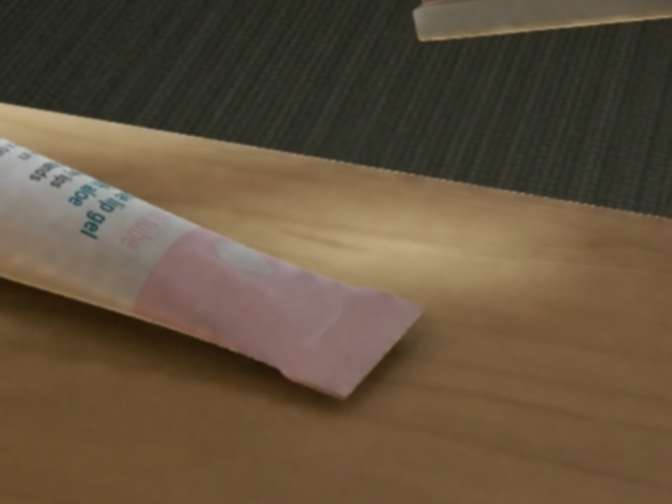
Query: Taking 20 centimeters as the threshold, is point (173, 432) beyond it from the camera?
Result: yep
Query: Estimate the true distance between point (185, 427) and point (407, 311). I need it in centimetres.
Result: 3.6 centimeters
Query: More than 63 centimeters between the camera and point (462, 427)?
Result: nope
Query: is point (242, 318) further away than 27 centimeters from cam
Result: yep
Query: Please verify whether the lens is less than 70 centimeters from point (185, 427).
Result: yep
